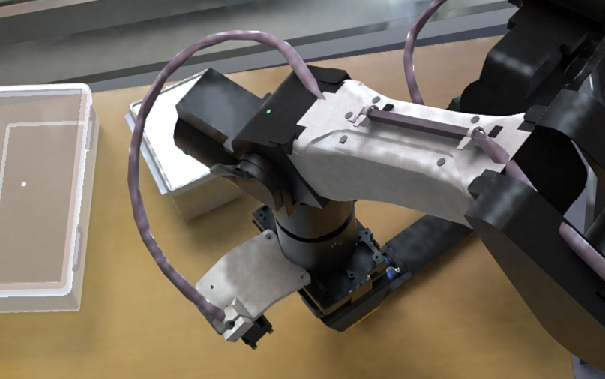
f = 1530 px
**Which of the clear plastic box at (x=15, y=199) or the surface at (x=601, y=306) is the shorter distance from the camera?**
the surface at (x=601, y=306)

**Need the camera-distance difference: the surface at (x=157, y=163) minus the surface at (x=222, y=97). I need it in centimeters.**
around 21.1 cm

**Figure out whether the surface at (x=313, y=278) or the surface at (x=424, y=181) is nearer the camera.**
the surface at (x=424, y=181)

**the depth at the surface at (x=294, y=70)? I need it in centimeters.**
around 96.8 cm

**how far is the surface at (x=424, y=181) from the clear plastic box at (x=15, y=199) in real life
I need it in centimeters.**
around 50.3 cm

